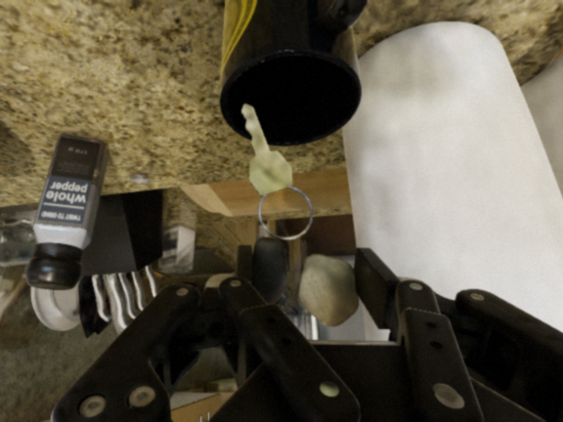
Need depth of the pepper mill at <58, 223> from the camera. Give it in centimeters. A rough figure will do. Answer in JSON. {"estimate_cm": 33}
Pixel <341, 123> is how far from the camera (centimeters)? A rough figure will do. Answer in JSON. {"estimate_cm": 22}
Quick check: how far is the pepper mill at <58, 223> from pixel <111, 326> (centimeters)? A rough figure will do. Answer in JSON. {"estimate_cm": 132}
Give me the depth of pixel <274, 23>. Give it in centimeters. A rough figure will do. Answer in JSON. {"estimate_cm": 17}
Quick one: depth of pixel <111, 326> (centimeters)? A rough figure will do. Answer in JSON. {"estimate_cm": 143}
